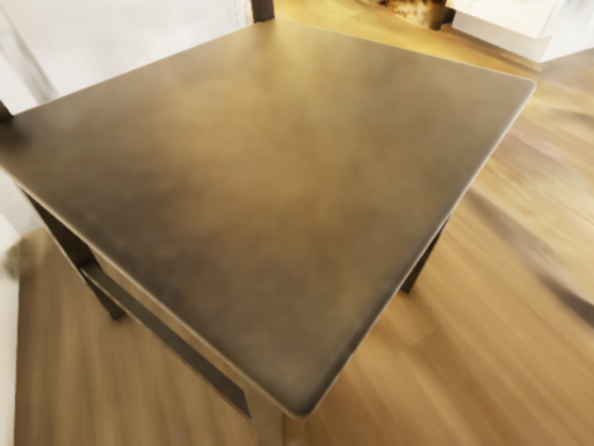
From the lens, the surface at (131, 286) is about 0.706m away.
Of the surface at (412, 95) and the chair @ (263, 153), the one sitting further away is the surface at (412, 95).
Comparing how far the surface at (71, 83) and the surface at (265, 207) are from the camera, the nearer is the surface at (265, 207).
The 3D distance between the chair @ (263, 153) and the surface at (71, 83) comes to 0.583m.
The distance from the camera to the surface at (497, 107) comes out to 0.341m.
